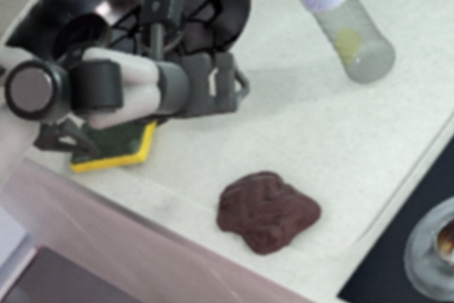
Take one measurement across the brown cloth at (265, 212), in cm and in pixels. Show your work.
Physical size ~ 9.0 cm
Edge pixels: (244, 242), (285, 184)
Size in pixels = sqrt((285 - 244)**2 + (242 - 184)**2) = 71 px
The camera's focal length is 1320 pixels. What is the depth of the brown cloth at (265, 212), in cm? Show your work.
Distance from the camera = focal length * physical size / size in pixels = 1320 * 9.0 / 71 = 167.3 cm
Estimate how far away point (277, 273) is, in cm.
153.0
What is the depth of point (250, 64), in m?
1.757
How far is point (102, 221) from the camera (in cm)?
209.6
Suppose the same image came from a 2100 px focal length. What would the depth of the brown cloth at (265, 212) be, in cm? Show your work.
Distance from the camera = focal length * physical size / size in pixels = 2100 * 9.0 / 71 = 266.2 cm
